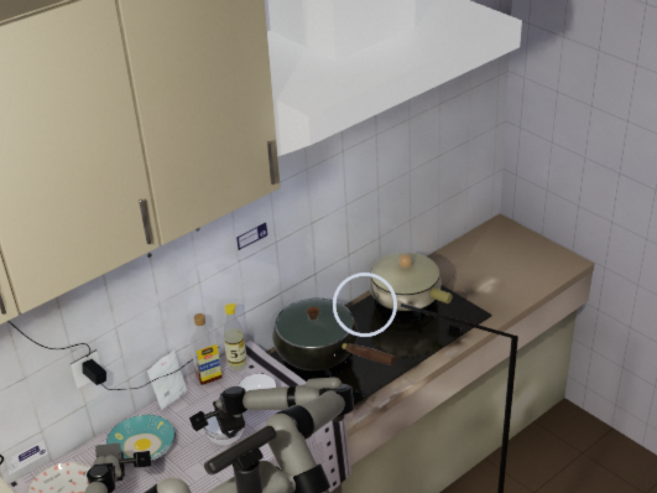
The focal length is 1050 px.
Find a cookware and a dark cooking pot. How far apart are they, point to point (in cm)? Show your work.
Cookware: pixel (401, 279), depth ≈ 357.5 cm
Dark cooking pot: pixel (340, 352), depth ≈ 333.5 cm
Offset in the image plane ≈ 31.6 cm
Depth offset = 357.5 - 333.5 = 24.0 cm
Straight-line distance = √(offset in the image plane² + depth offset²) = √(31.6² + 24.0²) = 39.7 cm
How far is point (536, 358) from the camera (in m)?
4.070
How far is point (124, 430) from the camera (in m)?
3.130
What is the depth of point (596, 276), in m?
3.952
